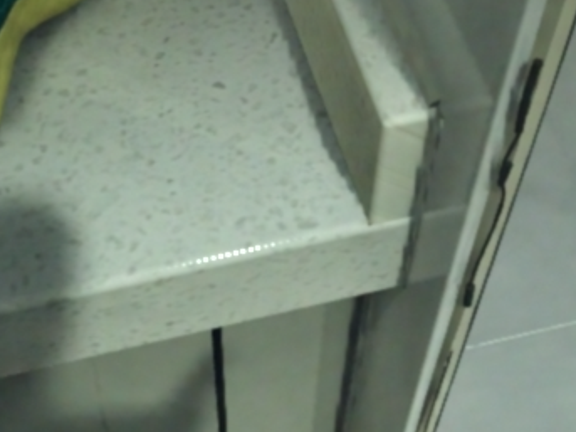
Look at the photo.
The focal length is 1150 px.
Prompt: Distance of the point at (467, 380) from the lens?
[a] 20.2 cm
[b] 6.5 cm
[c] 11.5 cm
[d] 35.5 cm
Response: d

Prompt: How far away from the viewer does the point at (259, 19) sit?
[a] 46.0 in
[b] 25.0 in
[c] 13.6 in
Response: c

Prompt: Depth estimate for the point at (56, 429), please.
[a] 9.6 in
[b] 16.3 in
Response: b

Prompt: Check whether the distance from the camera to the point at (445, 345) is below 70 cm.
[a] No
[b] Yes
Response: b

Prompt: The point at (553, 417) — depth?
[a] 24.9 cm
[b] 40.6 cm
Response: b

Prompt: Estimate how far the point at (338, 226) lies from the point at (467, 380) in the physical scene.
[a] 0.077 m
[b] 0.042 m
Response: a

